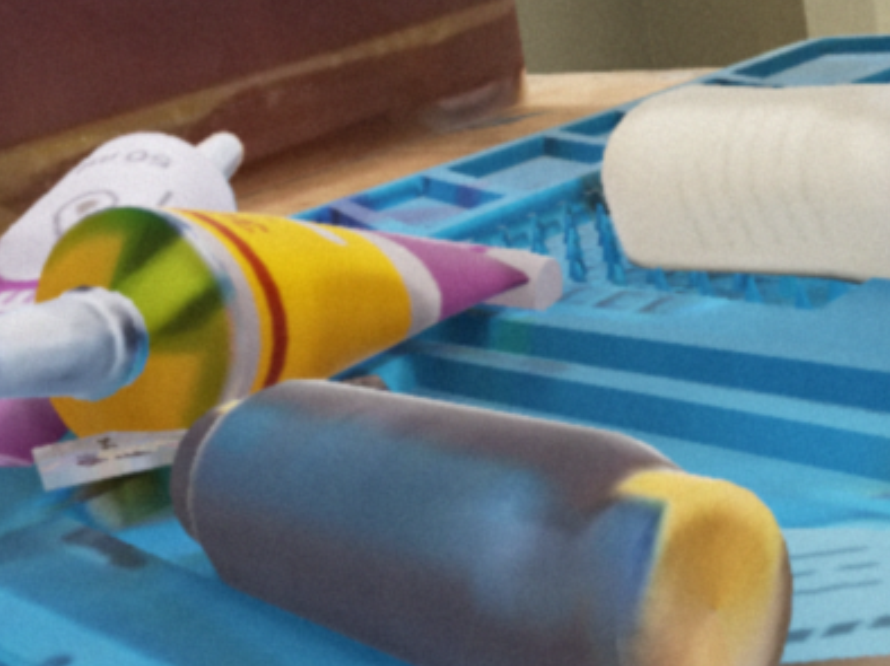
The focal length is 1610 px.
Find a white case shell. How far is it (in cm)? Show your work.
Position in the image: (866, 163)
Endpoints: (801, 88), (801, 277)
Size in the image = 277 - 88 = 189 px
True size: about 2.5 cm
Depth = focal length * true size / size in the image = 1610 * 2.5 / 189 = 21.3 cm
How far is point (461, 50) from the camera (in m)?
0.427
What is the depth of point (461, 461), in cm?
11.8
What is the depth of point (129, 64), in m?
0.358
